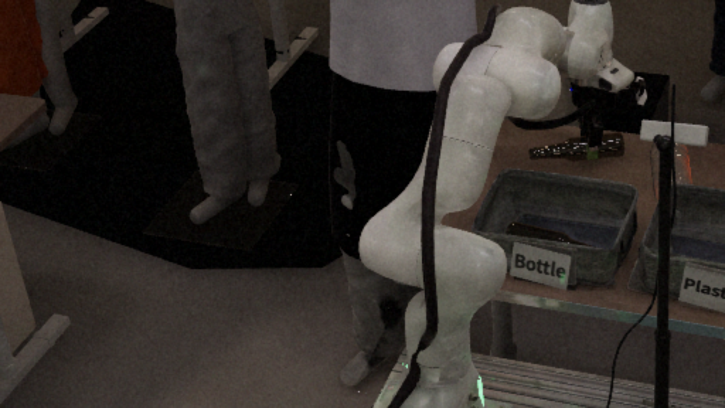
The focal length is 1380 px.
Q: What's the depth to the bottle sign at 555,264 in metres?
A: Roughly 2.53 metres.
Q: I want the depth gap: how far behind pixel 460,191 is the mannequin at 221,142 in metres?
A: Roughly 2.02 metres.
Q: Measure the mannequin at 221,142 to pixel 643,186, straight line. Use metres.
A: Roughly 1.76 metres.
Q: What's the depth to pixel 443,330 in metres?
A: Roughly 2.29 metres.
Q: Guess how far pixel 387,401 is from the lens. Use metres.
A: Roughly 2.53 metres.
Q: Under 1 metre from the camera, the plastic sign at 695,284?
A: No.
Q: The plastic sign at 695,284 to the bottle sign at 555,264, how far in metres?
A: Roughly 0.25 metres.
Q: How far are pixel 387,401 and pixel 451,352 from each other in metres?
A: Roughly 0.25 metres.
